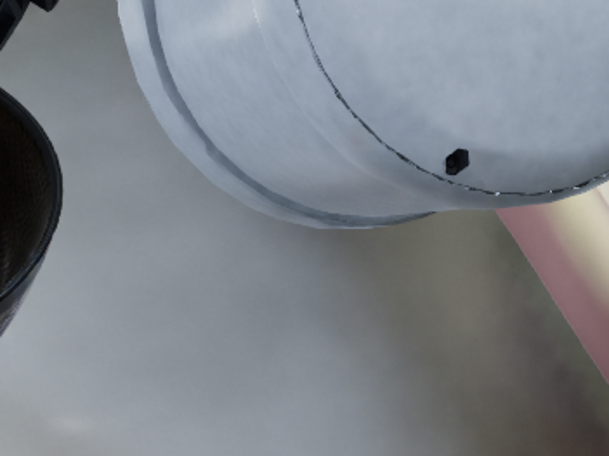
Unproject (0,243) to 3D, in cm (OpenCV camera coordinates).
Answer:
(-9.6, 0.5, 135.7)

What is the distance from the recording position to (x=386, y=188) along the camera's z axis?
3.244 ft

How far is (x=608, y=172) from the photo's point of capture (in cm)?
99.4

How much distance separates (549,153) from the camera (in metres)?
0.965

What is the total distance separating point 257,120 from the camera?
3.269ft

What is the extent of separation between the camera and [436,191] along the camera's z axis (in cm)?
96.7

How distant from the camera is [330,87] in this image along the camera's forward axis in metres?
0.953

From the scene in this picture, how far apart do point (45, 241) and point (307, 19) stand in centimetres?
36.3

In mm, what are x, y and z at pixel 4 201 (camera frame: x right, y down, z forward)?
(-95, -8, 1360)

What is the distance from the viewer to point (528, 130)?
962 mm

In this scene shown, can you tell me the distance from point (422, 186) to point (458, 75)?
2.8 cm

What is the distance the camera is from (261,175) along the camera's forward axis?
3.369 feet

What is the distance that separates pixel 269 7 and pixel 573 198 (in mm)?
650

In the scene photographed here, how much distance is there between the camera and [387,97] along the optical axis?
95.1cm

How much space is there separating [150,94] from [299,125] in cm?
6.7

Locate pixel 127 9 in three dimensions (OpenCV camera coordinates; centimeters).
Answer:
(-4.3, -5.3, 103.2)

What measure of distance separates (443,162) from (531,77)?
2.8 cm
